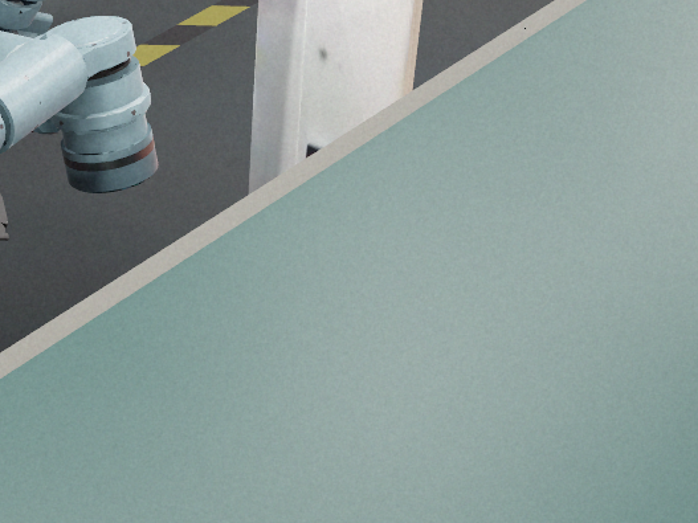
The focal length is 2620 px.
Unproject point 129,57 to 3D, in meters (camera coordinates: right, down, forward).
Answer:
(-0.145, -0.135, 1.725)

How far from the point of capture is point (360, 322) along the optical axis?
1230mm

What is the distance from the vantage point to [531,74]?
1439mm

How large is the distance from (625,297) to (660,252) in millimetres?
47

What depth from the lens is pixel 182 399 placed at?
1167 mm

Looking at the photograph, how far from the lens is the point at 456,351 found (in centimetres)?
121.7

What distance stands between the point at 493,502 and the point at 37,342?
0.735 feet

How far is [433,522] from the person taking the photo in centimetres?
111.4

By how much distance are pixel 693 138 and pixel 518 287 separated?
0.601ft

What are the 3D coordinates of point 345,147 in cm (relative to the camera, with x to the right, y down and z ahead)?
(-0.2, -5.9, 136.2)

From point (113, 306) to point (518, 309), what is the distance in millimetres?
192

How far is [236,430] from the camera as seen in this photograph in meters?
1.15

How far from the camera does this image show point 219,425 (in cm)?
115.4

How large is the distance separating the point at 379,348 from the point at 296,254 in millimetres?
83

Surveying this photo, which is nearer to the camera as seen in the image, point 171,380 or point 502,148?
point 171,380

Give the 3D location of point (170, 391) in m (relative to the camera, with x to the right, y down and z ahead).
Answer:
(-0.080, 0.058, 1.171)

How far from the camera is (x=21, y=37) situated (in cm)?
180.4

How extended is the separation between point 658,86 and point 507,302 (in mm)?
238

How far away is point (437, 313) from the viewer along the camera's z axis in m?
1.24
